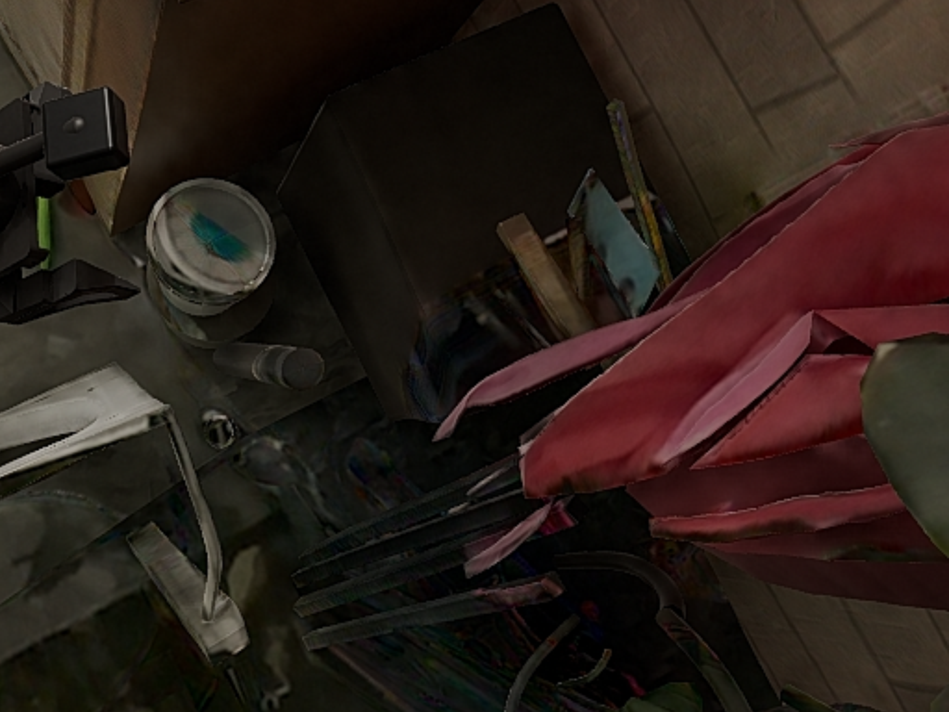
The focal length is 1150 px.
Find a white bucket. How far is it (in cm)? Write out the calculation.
Pixel: (210, 236)
Endpoints: (180, 183), (238, 300)
Size in the image = √((238 − 180)² + (300 − 183)²) = 131 px
True size ≈ 14.0 cm
Depth = focal length × true size ÷ size in the image = 1150 × 14.0 ÷ 131 = 122.9 cm
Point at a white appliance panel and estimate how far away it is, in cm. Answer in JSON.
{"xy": [202, 609], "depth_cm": 114.9}
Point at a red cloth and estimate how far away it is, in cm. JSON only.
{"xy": [788, 330], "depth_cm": 73.9}
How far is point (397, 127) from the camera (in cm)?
123.2
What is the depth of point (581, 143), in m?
1.269
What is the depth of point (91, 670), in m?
1.498
